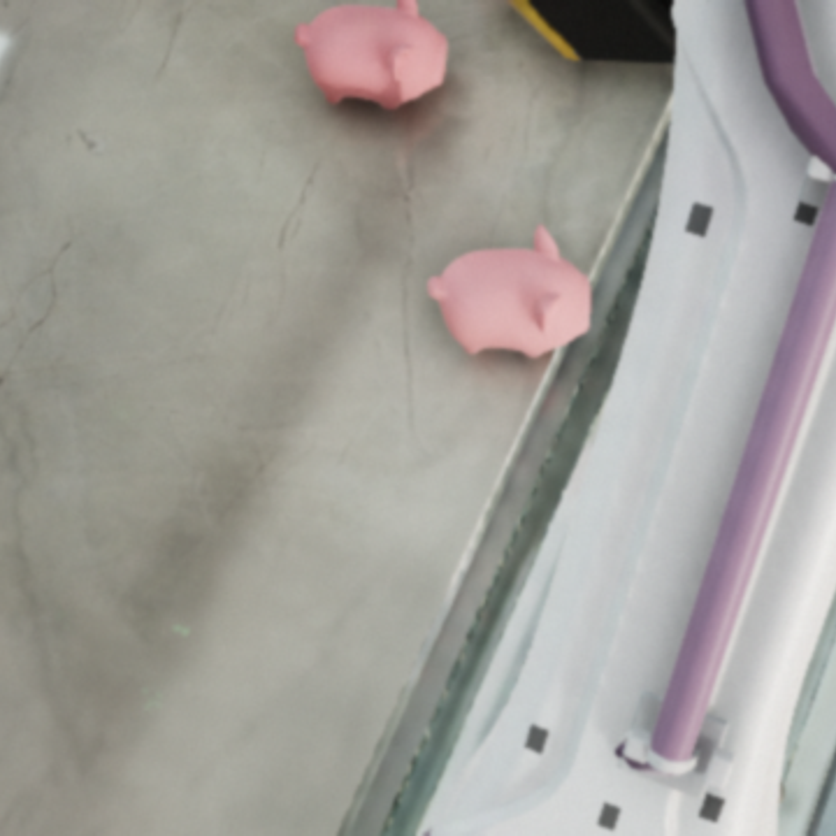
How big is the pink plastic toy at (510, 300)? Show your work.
True span ≈ 4.2 cm
Opposite edges: (448, 326), (580, 273)
Apparent span = √((580 − 448)² + (326 − 273)²) = 142 px
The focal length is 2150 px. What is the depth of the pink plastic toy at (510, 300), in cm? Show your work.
Distance from the camera = focal length × true span / apparent span = 2150 × 4.2 / 142 = 63.6 cm
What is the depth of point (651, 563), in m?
0.37
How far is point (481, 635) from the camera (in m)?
0.64
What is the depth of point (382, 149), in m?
0.69
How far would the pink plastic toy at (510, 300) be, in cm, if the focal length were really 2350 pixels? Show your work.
Distance from the camera = focal length × true span / apparent span = 2350 × 4.2 / 142 = 69.5 cm
